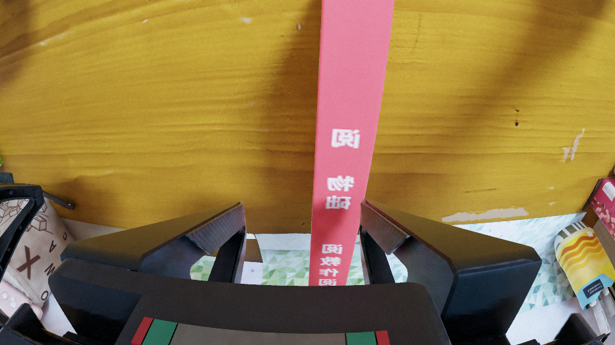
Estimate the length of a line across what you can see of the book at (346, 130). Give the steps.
Physical size ≈ 2.4 cm
Edge pixels: (315, 129), (376, 132)
Size in pixels = √((376 - 315)² + (132 - 129)²) = 61 px
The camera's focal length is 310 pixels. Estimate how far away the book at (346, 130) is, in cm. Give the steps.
Depth = focal length · physical size / size in pixels = 310 · 2.4 / 61 = 12.2 cm
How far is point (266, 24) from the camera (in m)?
0.25
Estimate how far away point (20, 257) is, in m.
0.31
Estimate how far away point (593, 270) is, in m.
0.31
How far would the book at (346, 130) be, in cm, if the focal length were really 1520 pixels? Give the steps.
Depth = focal length · physical size / size in pixels = 1520 · 2.4 / 61 = 59.8 cm
